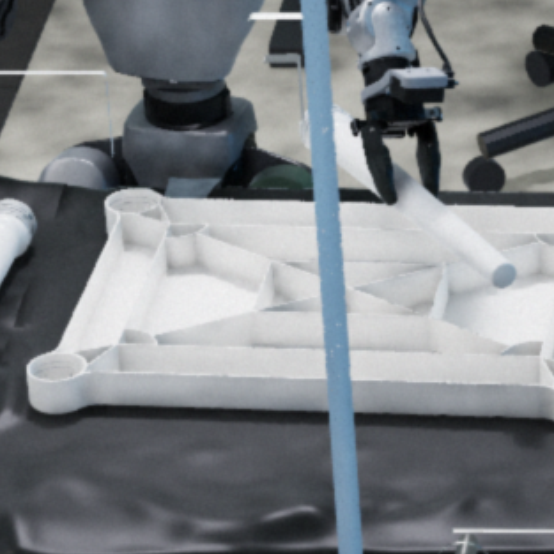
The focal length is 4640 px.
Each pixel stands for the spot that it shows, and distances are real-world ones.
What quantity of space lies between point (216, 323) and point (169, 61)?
19.55 inches

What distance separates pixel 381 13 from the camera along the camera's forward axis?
457.6 centimetres

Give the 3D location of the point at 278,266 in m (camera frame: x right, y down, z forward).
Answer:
(0.002, -0.011, 4.652)

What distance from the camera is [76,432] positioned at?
4447mm

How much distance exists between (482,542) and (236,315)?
1.503 feet

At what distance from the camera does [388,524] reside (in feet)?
13.939

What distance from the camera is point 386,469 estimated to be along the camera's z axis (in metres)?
4.344

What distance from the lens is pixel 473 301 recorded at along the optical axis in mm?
4626

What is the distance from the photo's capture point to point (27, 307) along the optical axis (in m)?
4.682

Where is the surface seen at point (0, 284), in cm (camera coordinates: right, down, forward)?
(-28.0, 0.7, 472.8)

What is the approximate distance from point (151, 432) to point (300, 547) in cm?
26.9

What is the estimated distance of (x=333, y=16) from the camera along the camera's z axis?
4.724 meters

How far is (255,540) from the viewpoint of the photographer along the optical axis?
13.908 feet

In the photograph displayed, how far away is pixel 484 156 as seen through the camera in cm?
647.2

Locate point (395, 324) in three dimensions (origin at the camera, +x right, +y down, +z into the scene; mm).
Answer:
(116, 47, 4540)
